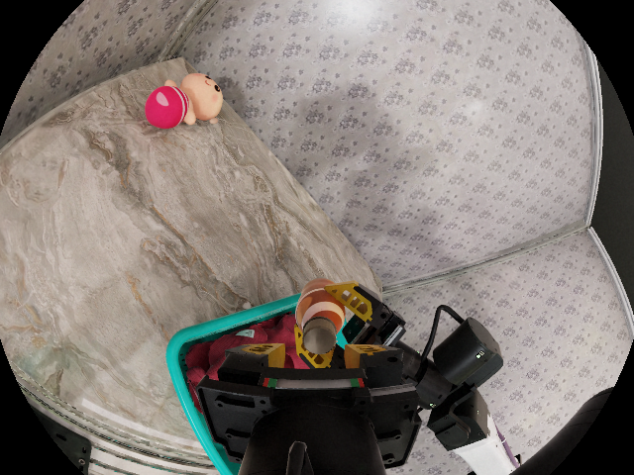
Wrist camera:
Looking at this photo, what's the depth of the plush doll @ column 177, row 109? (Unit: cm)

31.2 cm.

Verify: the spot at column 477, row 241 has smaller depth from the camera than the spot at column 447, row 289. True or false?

True.

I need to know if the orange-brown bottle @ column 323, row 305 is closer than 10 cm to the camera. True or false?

False.

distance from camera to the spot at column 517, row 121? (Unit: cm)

38.1 cm.

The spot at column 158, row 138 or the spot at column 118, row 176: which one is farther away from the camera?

The spot at column 158, row 138.

